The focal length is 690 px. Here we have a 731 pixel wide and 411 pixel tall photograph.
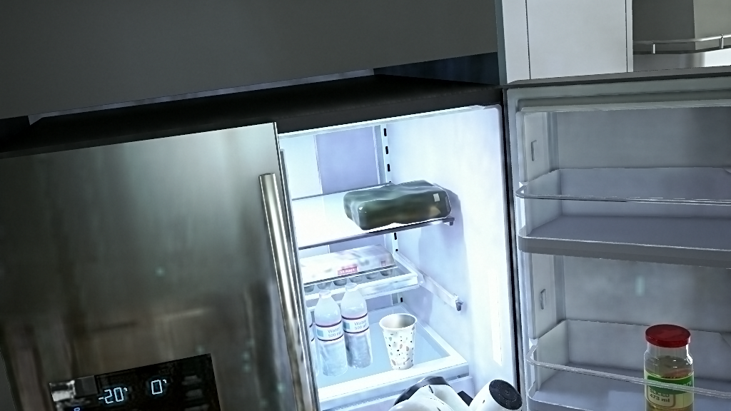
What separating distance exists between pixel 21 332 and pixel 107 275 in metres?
0.15

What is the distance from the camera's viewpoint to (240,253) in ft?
3.51

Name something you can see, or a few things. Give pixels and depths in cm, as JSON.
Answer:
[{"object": "speckled white cup", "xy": [402, 322], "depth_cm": 166.2}, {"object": "egg carton", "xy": [338, 271], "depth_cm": 170.4}, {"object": "jar", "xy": [674, 364], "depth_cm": 105.9}, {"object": "water bottle", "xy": [353, 335], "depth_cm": 163.1}]

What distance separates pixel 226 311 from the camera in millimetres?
1083

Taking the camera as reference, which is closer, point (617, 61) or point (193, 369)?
point (193, 369)

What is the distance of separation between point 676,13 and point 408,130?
87.8cm

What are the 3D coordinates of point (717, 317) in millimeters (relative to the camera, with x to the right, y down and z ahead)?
(611, 195, 1203)

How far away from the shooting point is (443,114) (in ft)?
4.08

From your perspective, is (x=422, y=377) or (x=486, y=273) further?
(x=422, y=377)

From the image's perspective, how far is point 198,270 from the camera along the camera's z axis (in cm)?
105.8

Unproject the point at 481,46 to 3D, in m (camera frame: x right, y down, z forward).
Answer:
(0.216, -0.295, 1.286)

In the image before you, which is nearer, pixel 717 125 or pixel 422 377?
pixel 717 125

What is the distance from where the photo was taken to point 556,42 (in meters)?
1.81

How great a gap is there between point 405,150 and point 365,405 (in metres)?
0.64

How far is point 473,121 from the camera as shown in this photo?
4.527 feet

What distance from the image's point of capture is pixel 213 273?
1.06 metres

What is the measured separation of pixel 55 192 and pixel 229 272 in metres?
0.28

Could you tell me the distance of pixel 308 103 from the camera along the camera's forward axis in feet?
4.49
